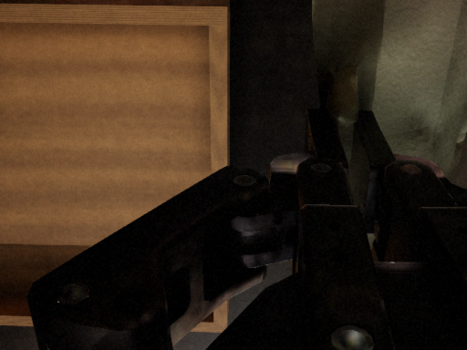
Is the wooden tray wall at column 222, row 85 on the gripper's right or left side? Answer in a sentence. The wooden tray wall at column 222, row 85 lies to the gripper's left.
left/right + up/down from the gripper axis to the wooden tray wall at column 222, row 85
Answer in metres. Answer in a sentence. To line the gripper up with the wooden tray wall at column 222, row 85 in its own frame, it should move 0.040 m left and 0.012 m down.
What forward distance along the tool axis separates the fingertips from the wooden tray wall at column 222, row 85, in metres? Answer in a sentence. The wooden tray wall at column 222, row 85 lies ahead of the gripper tips, along the gripper axis, by 0.078 m.
